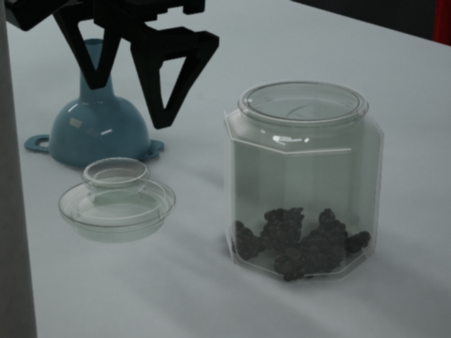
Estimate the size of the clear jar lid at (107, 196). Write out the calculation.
Real size ≈ 7.6 cm
Edge pixels: (81, 172), (150, 235)
Apparent size = √((150 - 81)² + (235 - 172)²) = 93 px
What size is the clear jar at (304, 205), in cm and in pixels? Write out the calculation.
Real size ≈ 15.8 cm
Edge pixels: (304, 81), (304, 283)
Apparent size = 283 - 81 = 202 px
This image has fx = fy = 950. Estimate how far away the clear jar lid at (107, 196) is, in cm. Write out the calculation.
Distance from the camera = focal length · real size / apparent size = 950 · 7.6 / 93 = 77.6 cm
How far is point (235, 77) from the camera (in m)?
1.150
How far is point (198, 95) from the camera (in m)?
1.089
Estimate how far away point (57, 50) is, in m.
1.256
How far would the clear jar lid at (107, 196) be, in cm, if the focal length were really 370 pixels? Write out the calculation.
Distance from the camera = focal length · real size / apparent size = 370 · 7.6 / 93 = 30.2 cm
